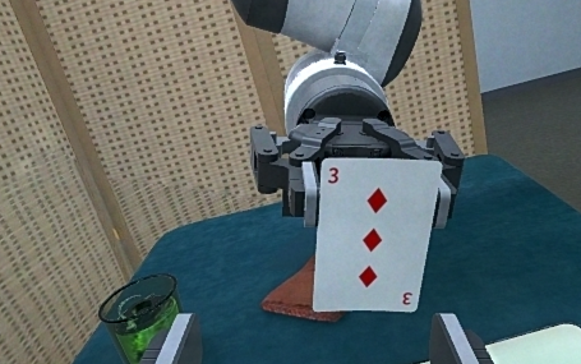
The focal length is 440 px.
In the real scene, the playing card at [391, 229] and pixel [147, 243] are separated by 110 cm, point to point.
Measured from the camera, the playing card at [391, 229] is 22 cm away.
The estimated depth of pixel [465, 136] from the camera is 115 cm.
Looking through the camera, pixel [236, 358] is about 51 cm away.
